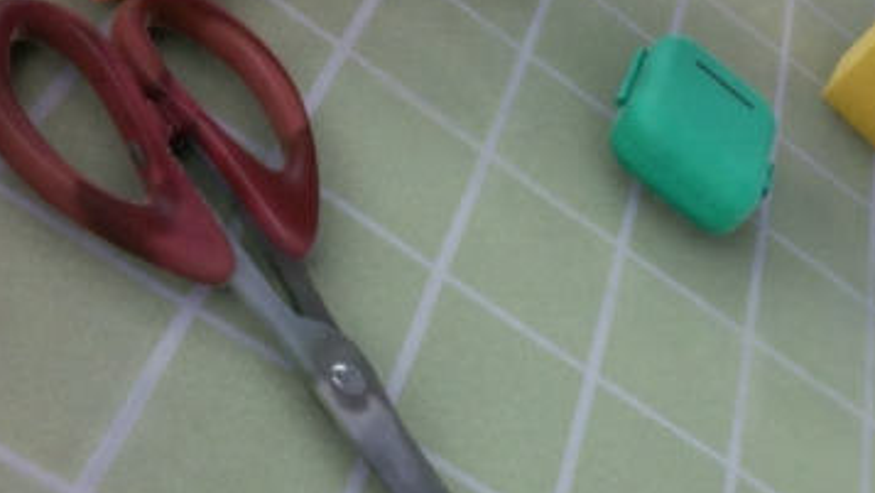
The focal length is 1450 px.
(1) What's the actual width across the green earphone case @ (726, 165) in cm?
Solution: Roughly 4.7 cm.
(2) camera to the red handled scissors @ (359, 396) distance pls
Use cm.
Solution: Somewhere near 25.5 cm.
